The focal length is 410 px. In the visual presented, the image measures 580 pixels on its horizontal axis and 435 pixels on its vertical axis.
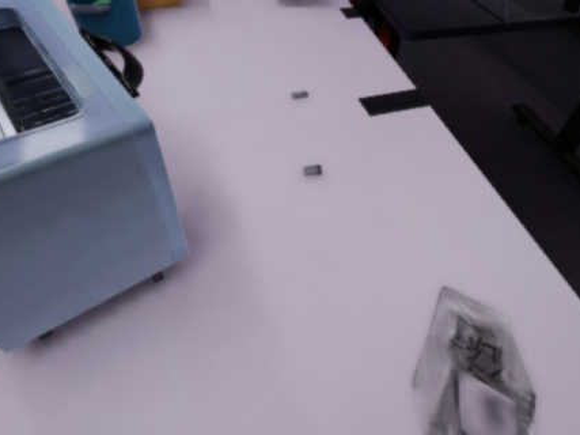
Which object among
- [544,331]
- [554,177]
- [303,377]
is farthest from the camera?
[554,177]

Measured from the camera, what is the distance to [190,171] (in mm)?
565

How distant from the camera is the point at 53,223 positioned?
12.33 inches

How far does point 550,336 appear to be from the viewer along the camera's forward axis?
420mm

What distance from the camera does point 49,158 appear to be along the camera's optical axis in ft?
0.92

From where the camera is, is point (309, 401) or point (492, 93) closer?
point (309, 401)

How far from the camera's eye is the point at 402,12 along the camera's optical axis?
0.81m

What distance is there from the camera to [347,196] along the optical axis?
21.34 inches

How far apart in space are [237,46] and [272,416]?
655mm

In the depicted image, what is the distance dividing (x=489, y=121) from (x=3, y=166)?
6.668 feet

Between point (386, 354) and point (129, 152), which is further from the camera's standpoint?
point (386, 354)

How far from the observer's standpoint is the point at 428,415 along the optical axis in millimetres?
368

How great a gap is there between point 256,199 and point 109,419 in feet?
0.94

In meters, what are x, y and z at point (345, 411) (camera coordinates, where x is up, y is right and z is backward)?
(-0.177, 0.051, -0.372)

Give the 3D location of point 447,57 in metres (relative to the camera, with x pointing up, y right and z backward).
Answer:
(0.899, 0.888, -2.273)

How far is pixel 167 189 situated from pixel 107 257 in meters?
0.08

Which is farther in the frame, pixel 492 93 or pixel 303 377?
pixel 492 93

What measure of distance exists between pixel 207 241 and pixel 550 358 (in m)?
0.39

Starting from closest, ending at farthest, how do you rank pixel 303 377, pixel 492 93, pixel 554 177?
pixel 303 377 < pixel 554 177 < pixel 492 93

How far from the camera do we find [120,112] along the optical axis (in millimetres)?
315

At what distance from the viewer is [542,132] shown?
1.74 meters

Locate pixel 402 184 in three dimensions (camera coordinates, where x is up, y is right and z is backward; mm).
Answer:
(46, 156, -559)

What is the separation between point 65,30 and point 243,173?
0.26 m
